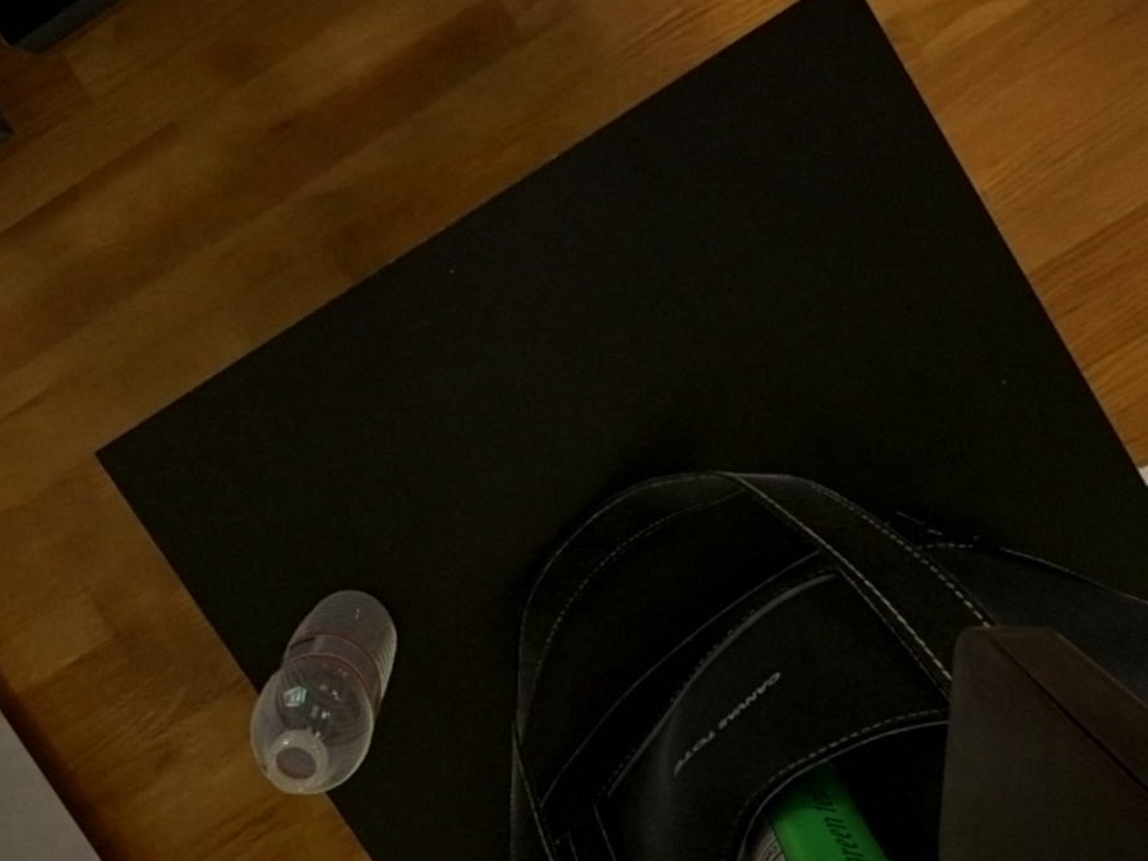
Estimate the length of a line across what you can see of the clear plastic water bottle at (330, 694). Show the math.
True span ≈ 5.9 cm
Edge pixels: (277, 668), (376, 718)
Apparent span = √((376 - 277)² + (718 - 668)²) = 111 px
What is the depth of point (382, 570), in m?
0.746
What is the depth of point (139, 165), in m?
1.157
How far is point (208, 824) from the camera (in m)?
1.243
